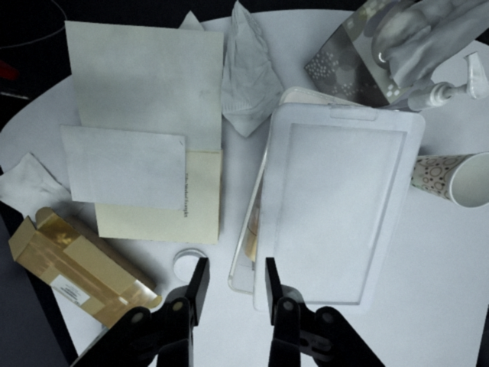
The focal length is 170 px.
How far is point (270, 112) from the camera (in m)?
0.334
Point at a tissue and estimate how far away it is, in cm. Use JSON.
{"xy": [426, 41], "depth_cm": 17.3}
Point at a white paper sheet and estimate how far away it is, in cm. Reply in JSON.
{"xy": [95, 159], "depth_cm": 31.3}
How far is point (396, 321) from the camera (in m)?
0.463
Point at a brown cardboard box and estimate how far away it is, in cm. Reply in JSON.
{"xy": [97, 293], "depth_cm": 35.9}
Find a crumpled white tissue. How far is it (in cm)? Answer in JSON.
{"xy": [252, 98], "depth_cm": 29.7}
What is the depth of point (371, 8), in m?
0.195
